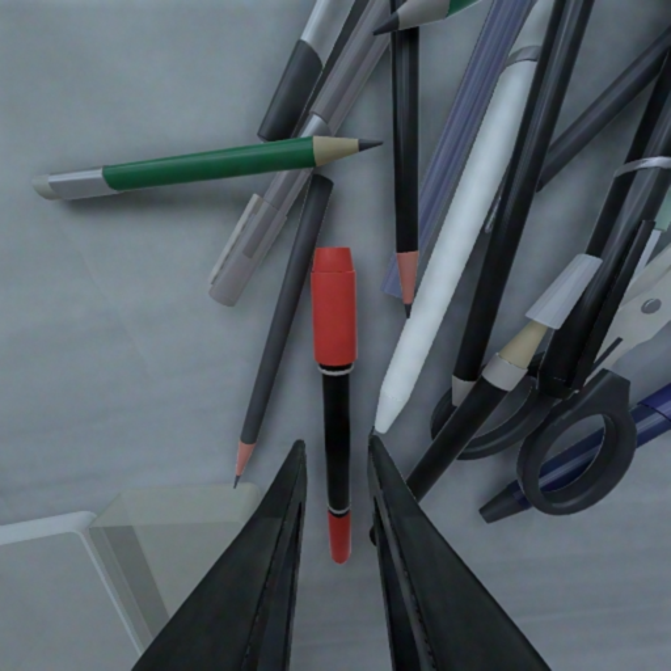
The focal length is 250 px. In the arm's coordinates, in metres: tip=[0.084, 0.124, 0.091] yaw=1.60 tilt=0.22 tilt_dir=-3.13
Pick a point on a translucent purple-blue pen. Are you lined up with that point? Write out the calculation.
Translucent purple-blue pen: pixel (513, 15)
Where the gripper would land: (336, 434)
Offset right in the image ~ 0.047 m
Offset up in the image ~ 0.129 m
Image right, in the arm's axes = (cos(yaw), sin(yaw)) = (cos(1.60), sin(1.60)) = (-0.029, 1.000)
Image up, in the arm's axes = (-sin(yaw), cos(yaw)) = (-1.000, -0.029)
Move = offset right * image right + offset up * image up = 0.047 * (-0.029, 1.000) + 0.129 * (-1.000, -0.029) = (-0.130, 0.043) m
New position = tip + move = (0.084, 0.124) + (-0.130, 0.043) = (-0.046, 0.167) m
Length of the move = sqrt((-0.130)**2 + 0.043**2) = 0.137 m
Lined up (within 0.02 m)? 0.137 >= 0.02, so no
